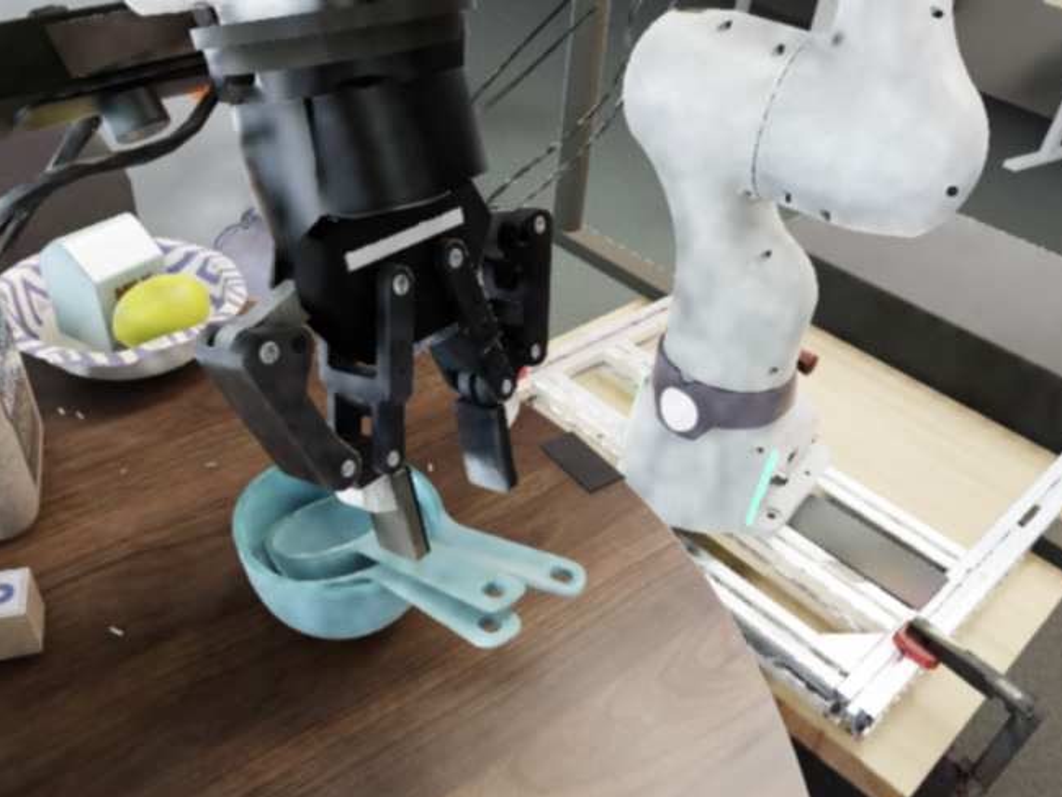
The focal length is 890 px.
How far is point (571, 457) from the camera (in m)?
0.539
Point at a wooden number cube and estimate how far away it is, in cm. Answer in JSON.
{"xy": [10, 611], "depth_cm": 37.8}
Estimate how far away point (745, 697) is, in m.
0.424
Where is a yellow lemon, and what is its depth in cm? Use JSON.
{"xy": [161, 306], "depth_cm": 52.0}
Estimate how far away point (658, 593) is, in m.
0.467
